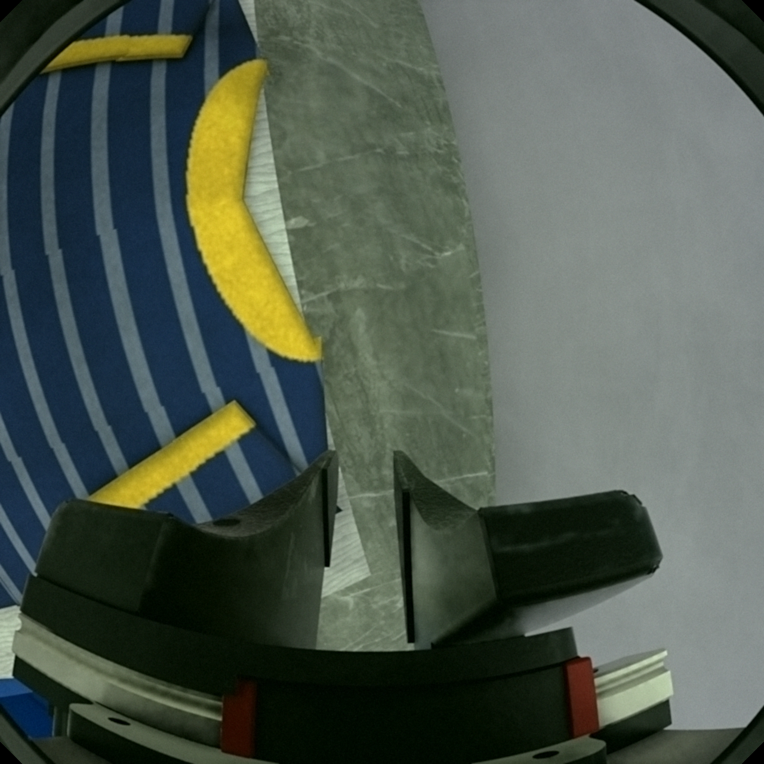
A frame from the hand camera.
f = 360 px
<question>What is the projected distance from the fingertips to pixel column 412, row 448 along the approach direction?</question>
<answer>0.105 m</answer>
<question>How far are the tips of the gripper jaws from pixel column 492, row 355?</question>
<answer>0.247 m</answer>
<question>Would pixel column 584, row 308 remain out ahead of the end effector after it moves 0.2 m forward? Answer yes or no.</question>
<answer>no</answer>
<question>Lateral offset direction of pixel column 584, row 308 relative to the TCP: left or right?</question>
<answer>right</answer>
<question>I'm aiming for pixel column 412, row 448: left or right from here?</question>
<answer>right</answer>
